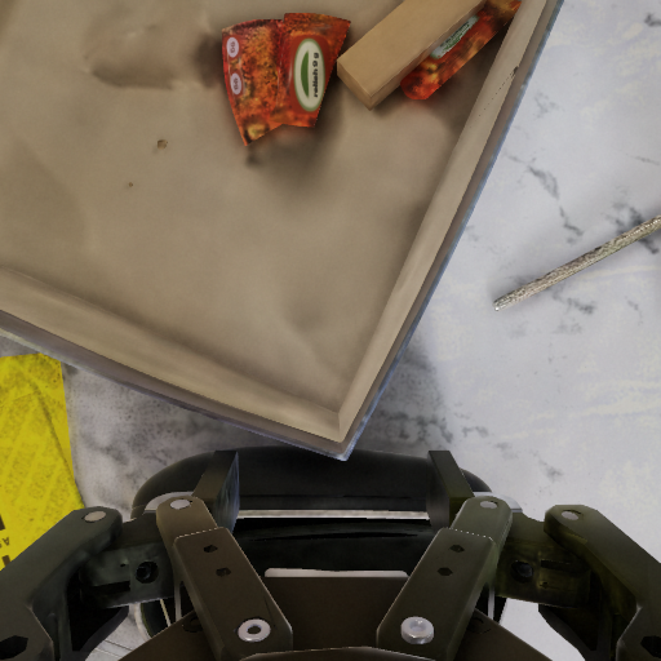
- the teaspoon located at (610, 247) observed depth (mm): 294
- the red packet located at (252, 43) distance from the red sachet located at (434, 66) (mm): 91
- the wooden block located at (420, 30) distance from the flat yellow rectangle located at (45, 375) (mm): 250
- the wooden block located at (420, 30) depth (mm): 285
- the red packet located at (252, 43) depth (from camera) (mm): 292
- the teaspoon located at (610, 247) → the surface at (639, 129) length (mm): 65
